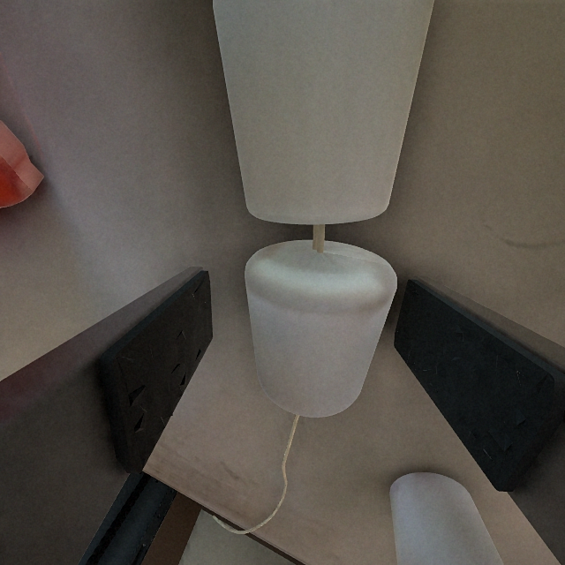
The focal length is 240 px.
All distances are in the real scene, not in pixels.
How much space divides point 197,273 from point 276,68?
2.01 inches

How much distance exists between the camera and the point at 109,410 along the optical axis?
0.118 feet

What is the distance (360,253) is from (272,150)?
0.035 meters

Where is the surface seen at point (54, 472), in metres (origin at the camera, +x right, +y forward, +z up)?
(-0.026, 0.028, -0.022)

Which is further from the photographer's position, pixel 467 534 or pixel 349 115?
pixel 467 534

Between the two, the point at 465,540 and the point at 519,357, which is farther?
the point at 465,540

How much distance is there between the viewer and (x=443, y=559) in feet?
0.273

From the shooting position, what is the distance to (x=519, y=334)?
43 millimetres

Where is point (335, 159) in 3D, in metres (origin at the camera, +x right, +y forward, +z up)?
(0.009, 0.040, 0.020)

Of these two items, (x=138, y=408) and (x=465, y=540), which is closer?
(x=138, y=408)

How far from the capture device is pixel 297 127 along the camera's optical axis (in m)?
0.038

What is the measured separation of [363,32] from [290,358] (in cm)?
5.6

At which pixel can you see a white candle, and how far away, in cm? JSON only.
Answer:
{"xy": [305, 374], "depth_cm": 5.7}

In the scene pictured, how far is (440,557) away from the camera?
3.31 inches

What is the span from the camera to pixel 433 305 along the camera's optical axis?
0.060 m

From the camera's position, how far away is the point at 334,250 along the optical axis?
0.064 meters

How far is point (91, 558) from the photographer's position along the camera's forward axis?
387 mm
